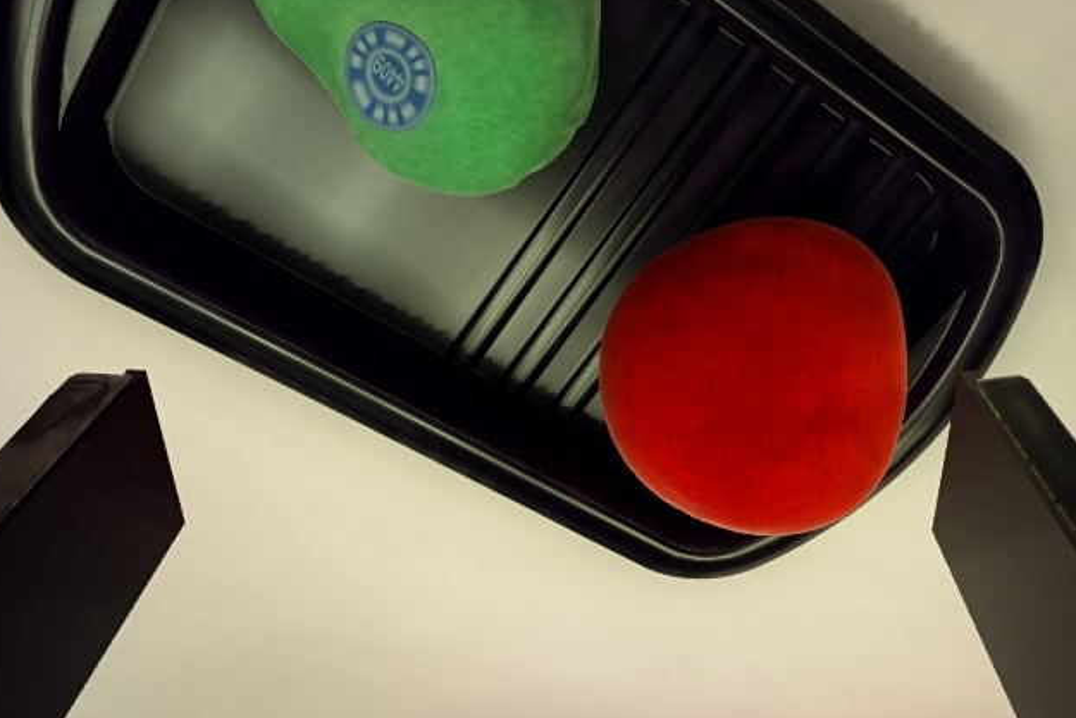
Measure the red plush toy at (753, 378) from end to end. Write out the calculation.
True size ~ 7.4 cm
Endpoints: (753, 219), (753, 533)
Size in pixels = 533 - 219 = 314 px
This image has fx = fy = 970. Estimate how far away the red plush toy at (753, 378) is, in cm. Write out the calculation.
Depth = focal length * true size / size in pixels = 970 * 7.4 / 314 = 22.9 cm
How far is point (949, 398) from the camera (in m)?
0.265
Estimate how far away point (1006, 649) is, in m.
0.090
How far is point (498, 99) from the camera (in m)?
0.187
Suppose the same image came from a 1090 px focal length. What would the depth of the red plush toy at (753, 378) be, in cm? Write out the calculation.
Depth = focal length * true size / size in pixels = 1090 * 7.4 / 314 = 25.7 cm
